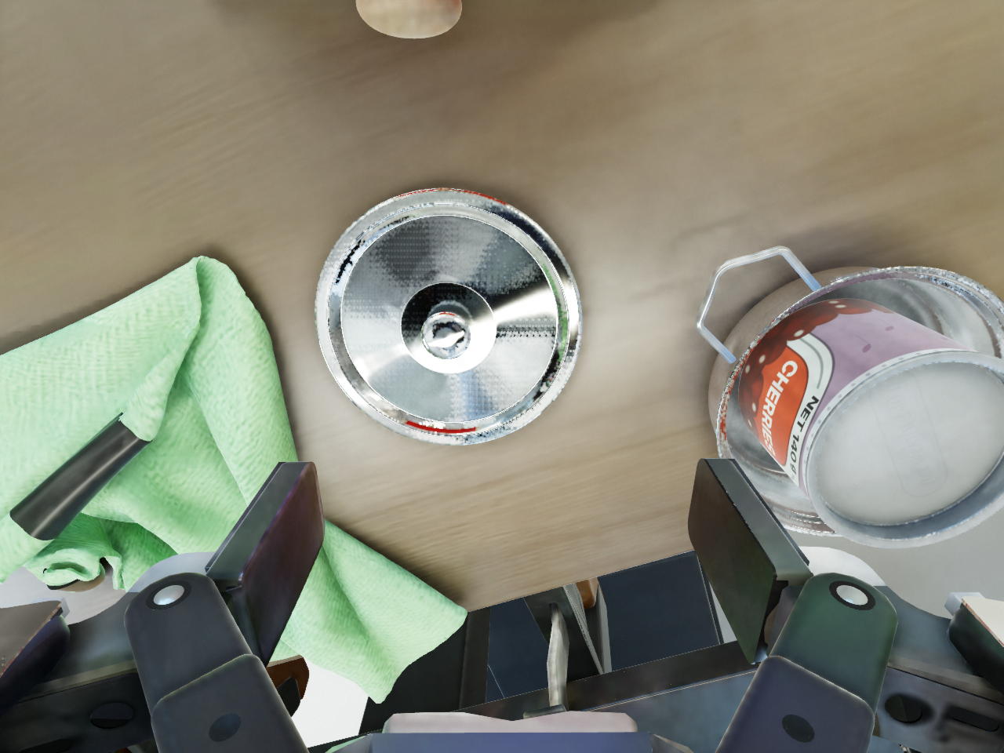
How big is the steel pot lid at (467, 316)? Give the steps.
Real span: about 9.8 cm
Endpoints: (314, 316), (581, 316)
Span in the image = 581 - 314 = 267 px
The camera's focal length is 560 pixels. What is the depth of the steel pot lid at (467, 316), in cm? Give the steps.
Depth = focal length * real span / span in the image = 560 * 9.8 / 267 = 20.6 cm
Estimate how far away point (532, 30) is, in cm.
17.2
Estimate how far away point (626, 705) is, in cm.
25.1
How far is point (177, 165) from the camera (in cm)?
18.9
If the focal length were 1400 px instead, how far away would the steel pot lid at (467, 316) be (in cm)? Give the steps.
Depth = focal length * real span / span in the image = 1400 * 9.8 / 267 = 51.4 cm
